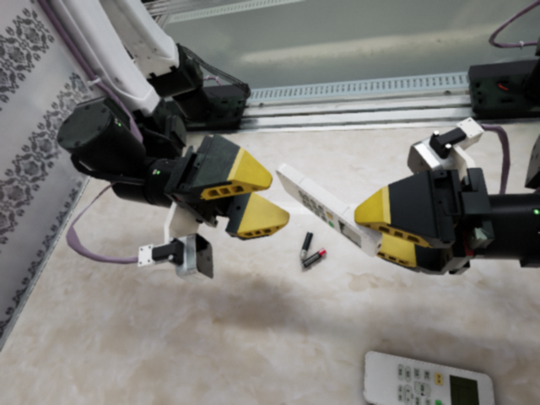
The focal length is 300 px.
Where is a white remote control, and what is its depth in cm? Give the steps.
Pixel: (337, 218)
Edge pixels: (278, 168), (381, 248)
Span in the image = sqrt((381 - 278)^2 + (248 - 168)^2) = 130 px
Real span ≈ 12.9 cm
Depth = focal length * real span / span in the image = 300 * 12.9 / 130 = 29.8 cm
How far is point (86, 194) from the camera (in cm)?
64.0
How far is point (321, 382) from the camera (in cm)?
37.1
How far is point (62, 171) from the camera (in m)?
0.680
